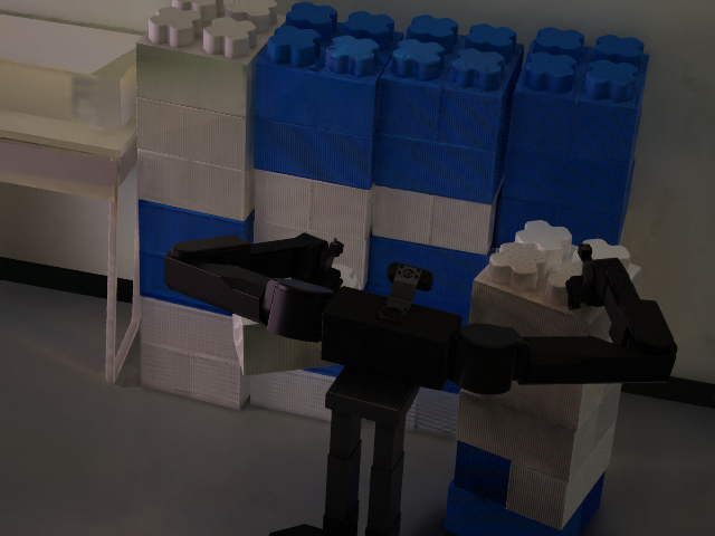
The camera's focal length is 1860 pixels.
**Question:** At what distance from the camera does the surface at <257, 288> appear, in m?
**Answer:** Approximately 3.86 m

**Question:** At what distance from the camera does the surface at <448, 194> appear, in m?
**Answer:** Approximately 4.66 m

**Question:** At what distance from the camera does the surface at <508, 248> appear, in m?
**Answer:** Approximately 4.35 m

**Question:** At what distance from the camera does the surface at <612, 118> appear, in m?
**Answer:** Approximately 4.49 m

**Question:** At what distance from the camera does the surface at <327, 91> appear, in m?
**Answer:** Approximately 4.55 m

